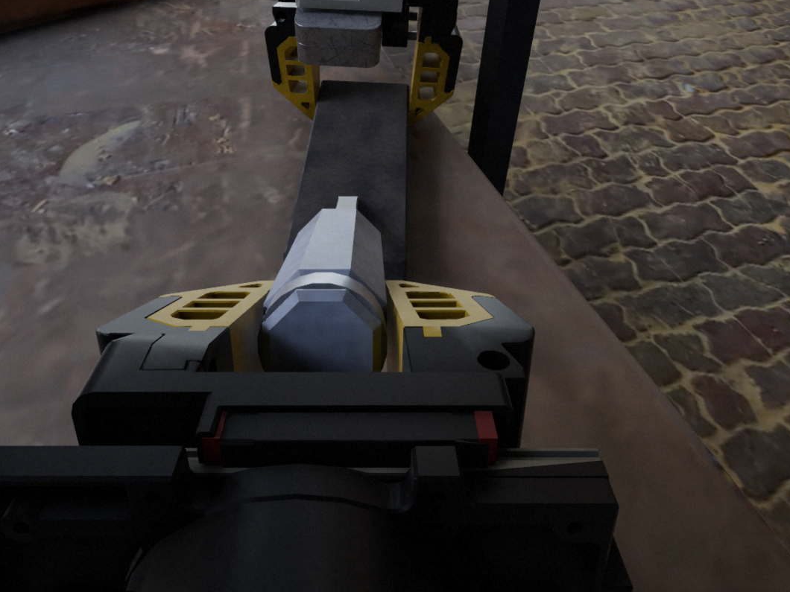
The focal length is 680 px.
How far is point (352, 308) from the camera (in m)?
0.15
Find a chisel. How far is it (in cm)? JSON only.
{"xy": [302, 321], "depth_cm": 14.6}
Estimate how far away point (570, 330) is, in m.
0.31
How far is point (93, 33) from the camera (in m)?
0.54
